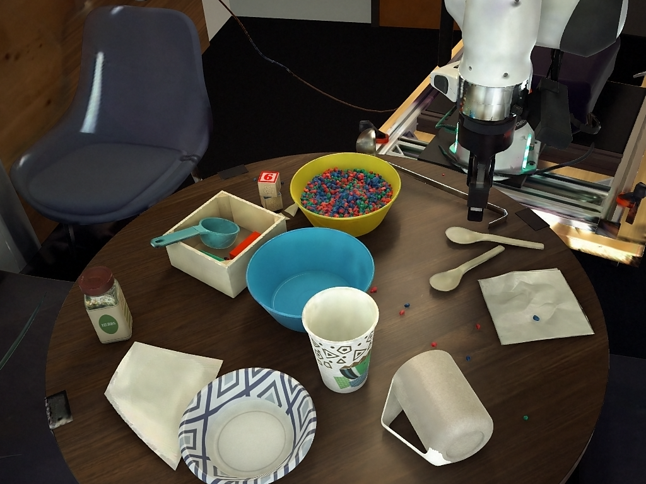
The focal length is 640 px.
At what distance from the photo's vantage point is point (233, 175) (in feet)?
3.824

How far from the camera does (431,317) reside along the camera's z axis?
2.894ft

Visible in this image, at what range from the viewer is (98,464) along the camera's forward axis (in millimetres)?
747

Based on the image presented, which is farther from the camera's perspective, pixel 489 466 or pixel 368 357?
pixel 368 357

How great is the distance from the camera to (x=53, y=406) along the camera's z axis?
811 millimetres

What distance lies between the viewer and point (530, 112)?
31.67 inches

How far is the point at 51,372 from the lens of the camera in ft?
2.800

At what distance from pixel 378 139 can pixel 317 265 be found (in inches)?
22.12

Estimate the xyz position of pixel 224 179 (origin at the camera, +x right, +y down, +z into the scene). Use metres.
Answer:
(-0.177, -0.113, 1.159)

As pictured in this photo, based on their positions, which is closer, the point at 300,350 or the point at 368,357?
the point at 368,357

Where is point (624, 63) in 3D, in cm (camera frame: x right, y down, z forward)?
(76.7, -45.5, 163.1)

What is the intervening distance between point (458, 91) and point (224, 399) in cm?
48.0

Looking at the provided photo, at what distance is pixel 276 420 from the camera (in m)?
0.774

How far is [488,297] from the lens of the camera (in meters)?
0.898

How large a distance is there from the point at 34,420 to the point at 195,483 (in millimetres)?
1008

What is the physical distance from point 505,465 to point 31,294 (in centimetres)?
158.5

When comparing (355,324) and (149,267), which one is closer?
(355,324)
